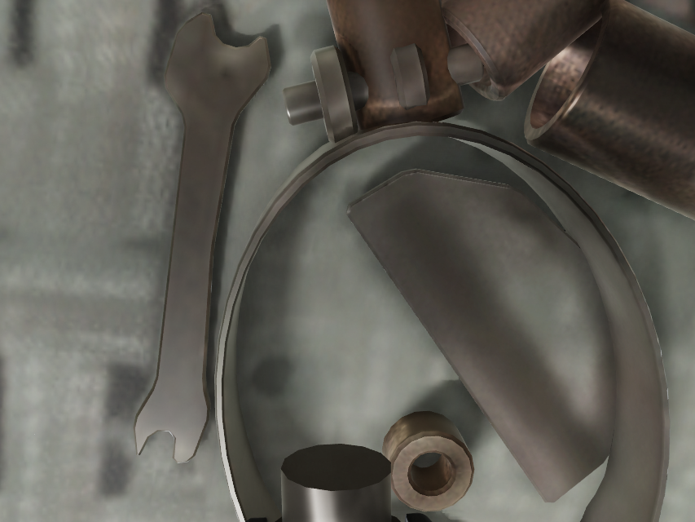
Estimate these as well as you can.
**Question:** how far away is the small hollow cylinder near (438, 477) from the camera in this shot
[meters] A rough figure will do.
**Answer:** 0.19 m

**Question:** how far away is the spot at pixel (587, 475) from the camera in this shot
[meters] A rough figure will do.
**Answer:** 0.20 m

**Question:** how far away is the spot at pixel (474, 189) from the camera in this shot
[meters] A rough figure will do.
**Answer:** 0.18 m

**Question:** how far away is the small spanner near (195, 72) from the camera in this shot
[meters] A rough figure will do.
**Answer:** 0.17 m

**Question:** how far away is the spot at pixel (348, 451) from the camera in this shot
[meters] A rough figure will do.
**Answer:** 0.10 m

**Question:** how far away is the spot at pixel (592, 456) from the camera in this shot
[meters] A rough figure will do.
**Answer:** 0.20 m

